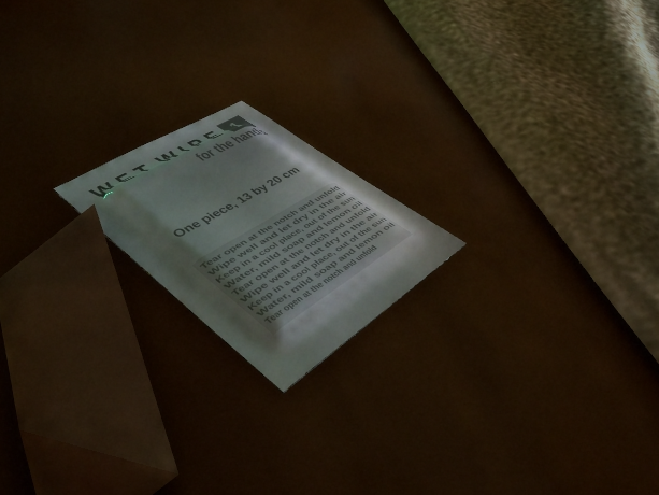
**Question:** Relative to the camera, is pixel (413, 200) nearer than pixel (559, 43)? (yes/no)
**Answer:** Yes.

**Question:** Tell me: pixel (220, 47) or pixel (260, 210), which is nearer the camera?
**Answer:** pixel (260, 210)

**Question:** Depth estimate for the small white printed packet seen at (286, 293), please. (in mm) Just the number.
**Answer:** 170

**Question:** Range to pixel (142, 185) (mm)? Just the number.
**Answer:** 187

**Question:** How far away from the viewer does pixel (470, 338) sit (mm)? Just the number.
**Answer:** 173

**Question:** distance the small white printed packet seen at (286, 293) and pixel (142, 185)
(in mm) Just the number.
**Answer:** 48

